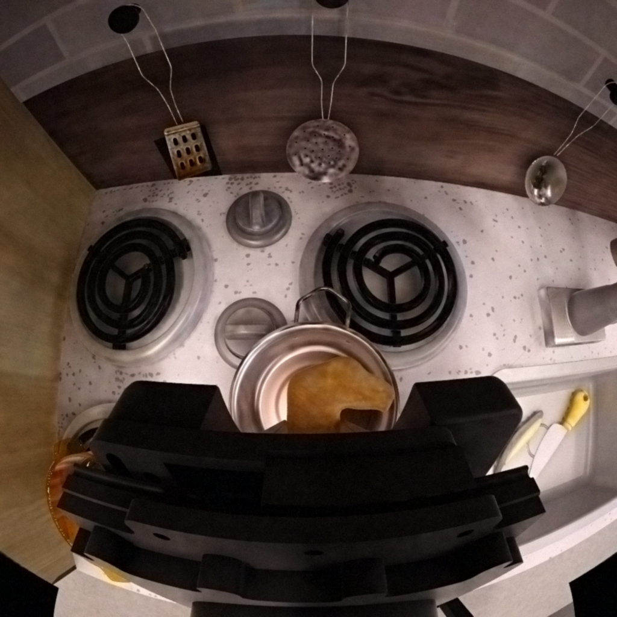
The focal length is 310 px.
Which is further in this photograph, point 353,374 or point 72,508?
point 353,374

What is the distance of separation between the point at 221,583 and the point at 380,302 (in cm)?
19.2

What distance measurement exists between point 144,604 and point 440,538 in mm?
1246

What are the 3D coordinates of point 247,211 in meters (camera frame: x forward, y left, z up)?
(0.228, 0.047, 0.076)

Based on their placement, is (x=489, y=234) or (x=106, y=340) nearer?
(x=106, y=340)

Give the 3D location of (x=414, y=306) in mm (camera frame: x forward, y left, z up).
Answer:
(205, -74, 1)

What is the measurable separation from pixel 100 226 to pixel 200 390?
10.79 inches

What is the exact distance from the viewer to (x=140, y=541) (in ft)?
0.106

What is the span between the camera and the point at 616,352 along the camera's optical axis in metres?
0.218

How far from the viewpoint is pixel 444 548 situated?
0.104 feet

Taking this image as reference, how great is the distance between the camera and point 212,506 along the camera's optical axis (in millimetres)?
38

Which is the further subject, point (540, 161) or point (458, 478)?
point (540, 161)

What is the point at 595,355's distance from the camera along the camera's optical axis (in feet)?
0.712

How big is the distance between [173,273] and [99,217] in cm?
12.5

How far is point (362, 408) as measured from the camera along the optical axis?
0.151 metres

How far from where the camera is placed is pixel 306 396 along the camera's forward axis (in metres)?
0.150

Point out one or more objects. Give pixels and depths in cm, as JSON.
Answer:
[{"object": "stove knob", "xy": [263, 219], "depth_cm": 22.2}, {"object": "silver hanging soup ladle", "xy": [552, 176], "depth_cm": 20.1}, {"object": "knife", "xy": [548, 451], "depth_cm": 25.1}, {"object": "hanging slotted spatula", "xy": [171, 134], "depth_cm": 17.9}, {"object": "round hanging utensil", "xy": [312, 127], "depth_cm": 18.9}]

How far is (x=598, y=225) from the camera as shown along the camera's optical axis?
0.851ft
